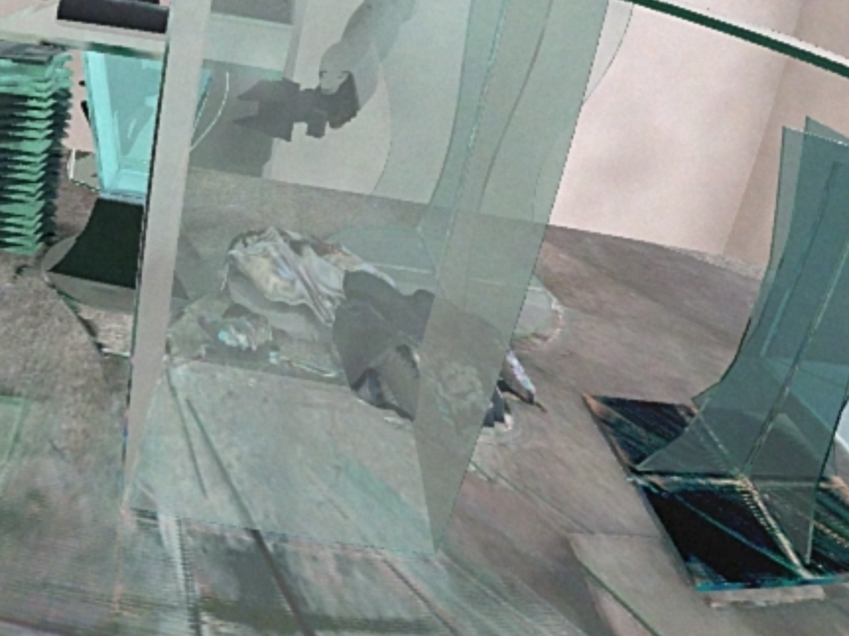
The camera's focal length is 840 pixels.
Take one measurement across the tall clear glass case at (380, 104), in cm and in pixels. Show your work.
Physical size ≈ 24.7 cm
Edges: (161, 63), (570, 141)
Size in pixels = √((570 − 161)² + (141 − 63)²) = 416 px
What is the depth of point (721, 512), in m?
0.709
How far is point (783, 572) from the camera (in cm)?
63.6
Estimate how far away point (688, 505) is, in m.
0.715
